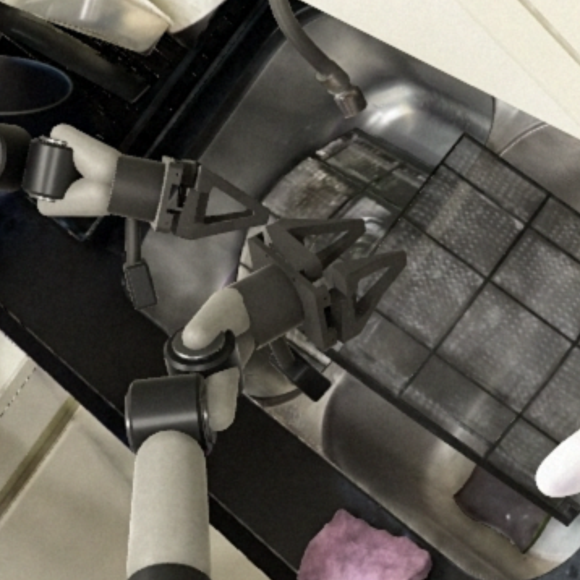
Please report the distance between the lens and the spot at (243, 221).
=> Around 1.71 meters.
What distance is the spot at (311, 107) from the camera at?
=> Around 2.09 meters.
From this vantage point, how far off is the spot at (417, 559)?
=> Around 1.58 meters.
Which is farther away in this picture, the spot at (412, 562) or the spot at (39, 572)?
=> The spot at (39, 572).
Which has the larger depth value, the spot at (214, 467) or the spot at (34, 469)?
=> The spot at (34, 469).
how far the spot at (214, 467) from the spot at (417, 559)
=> Around 0.28 meters.
